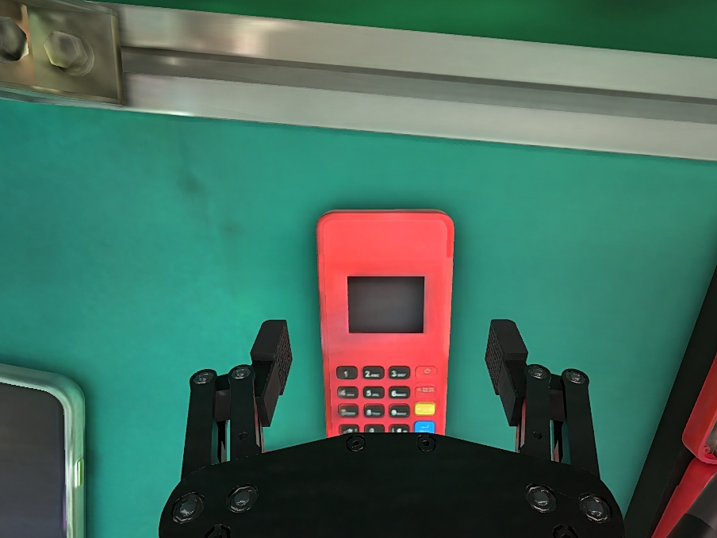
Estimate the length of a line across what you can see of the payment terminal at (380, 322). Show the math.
Real size ≈ 6.2 cm
Endpoints: (320, 323), (450, 321)
Size in pixels = sqrt((450 - 320)^2 + (323 - 321)^2) = 130 px
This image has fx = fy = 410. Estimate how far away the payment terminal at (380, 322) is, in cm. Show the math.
Distance from the camera = focal length * real size / size in pixels = 410 * 6.2 / 130 = 19.6 cm
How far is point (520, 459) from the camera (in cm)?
9.1
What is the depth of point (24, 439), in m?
0.217
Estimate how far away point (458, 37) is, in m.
0.172
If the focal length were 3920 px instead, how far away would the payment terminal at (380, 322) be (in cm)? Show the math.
Distance from the camera = focal length * real size / size in pixels = 3920 * 6.2 / 130 = 187.0 cm
